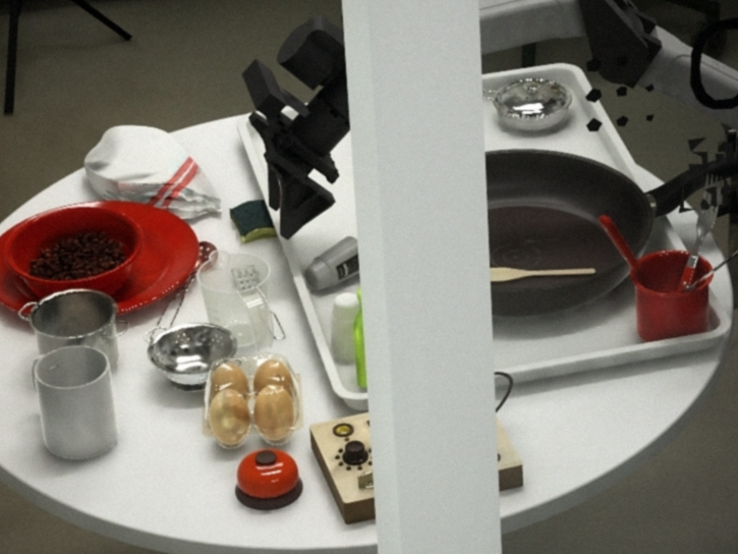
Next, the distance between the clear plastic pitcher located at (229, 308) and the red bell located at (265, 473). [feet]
0.9 feet
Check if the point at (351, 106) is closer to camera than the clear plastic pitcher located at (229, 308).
Yes
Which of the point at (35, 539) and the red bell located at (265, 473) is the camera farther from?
The point at (35, 539)
